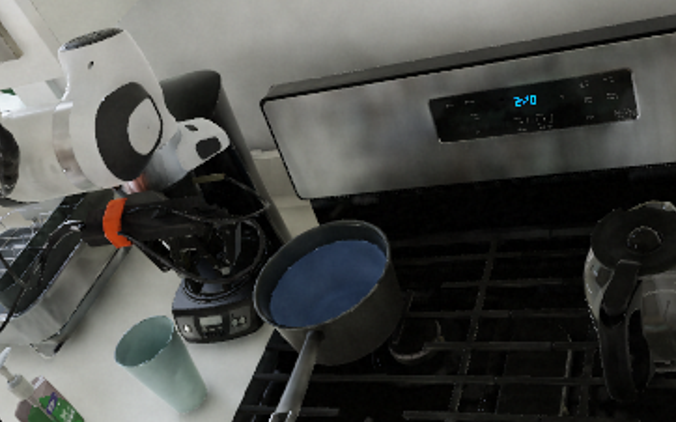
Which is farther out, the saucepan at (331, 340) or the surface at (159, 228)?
The saucepan at (331, 340).
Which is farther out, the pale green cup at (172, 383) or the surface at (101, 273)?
The surface at (101, 273).
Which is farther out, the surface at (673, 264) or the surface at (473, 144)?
The surface at (473, 144).
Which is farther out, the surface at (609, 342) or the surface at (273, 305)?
The surface at (273, 305).
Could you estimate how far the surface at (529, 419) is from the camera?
Approximately 87.5 centimeters.
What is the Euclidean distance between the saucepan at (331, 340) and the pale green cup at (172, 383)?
Approximately 24.5 centimeters.
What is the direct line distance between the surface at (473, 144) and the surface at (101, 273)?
Approximately 72.6 centimeters.
